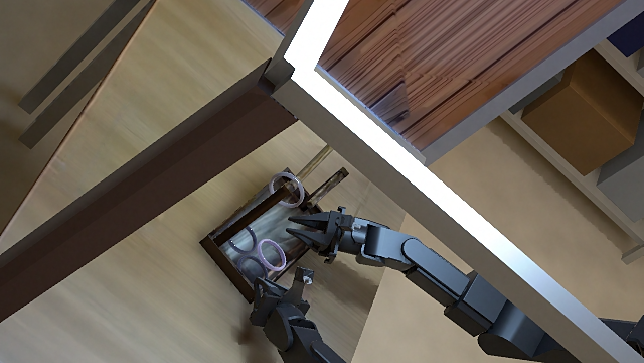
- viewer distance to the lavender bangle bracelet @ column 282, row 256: 2.8 metres.
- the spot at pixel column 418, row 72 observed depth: 3.2 metres.
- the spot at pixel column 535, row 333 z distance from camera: 2.8 metres.
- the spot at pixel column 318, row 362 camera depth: 2.5 metres.
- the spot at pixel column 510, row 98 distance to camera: 3.2 metres.
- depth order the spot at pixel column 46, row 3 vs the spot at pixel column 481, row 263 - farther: The spot at pixel column 46, row 3.
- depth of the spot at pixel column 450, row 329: 4.2 metres.
